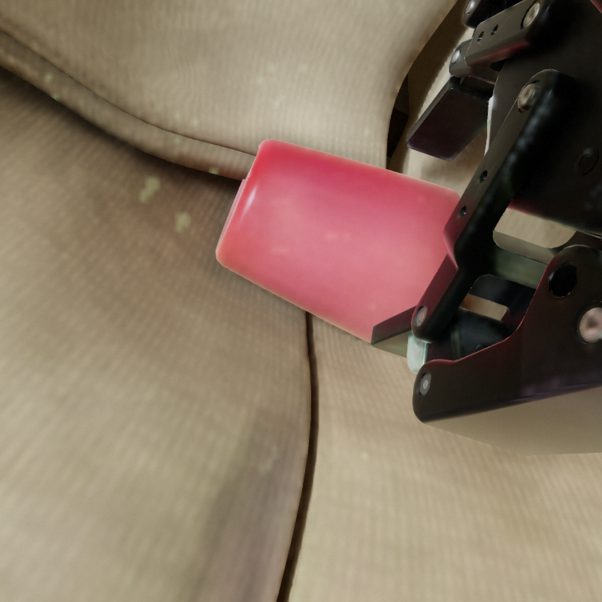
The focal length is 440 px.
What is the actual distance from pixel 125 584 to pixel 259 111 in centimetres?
16.7

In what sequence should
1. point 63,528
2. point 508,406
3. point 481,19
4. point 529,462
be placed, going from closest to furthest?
point 508,406
point 63,528
point 481,19
point 529,462

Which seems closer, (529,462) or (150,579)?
(150,579)

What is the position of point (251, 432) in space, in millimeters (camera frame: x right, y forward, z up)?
(-16, 143, -39)

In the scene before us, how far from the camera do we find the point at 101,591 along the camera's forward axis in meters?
0.10

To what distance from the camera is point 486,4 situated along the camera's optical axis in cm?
14.1

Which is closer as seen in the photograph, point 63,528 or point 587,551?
point 63,528

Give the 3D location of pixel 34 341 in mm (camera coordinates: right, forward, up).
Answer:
(-76, 121, -11)

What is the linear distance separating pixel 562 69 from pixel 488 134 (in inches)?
1.05

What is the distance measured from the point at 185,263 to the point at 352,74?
11.1 cm

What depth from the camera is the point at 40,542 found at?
0.10m

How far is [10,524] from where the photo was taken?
0.10 metres

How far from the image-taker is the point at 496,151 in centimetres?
9.6

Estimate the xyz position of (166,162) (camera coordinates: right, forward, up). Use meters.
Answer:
(-0.068, 0.207, 0.070)

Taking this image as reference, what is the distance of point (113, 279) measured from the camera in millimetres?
152

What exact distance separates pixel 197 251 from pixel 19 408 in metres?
0.11

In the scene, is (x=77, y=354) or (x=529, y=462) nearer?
(x=77, y=354)

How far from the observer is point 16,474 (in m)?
0.10

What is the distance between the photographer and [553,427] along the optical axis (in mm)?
86

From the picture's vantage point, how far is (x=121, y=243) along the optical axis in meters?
0.17

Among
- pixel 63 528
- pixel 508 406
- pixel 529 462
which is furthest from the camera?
pixel 529 462

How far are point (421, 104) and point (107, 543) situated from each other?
231 millimetres
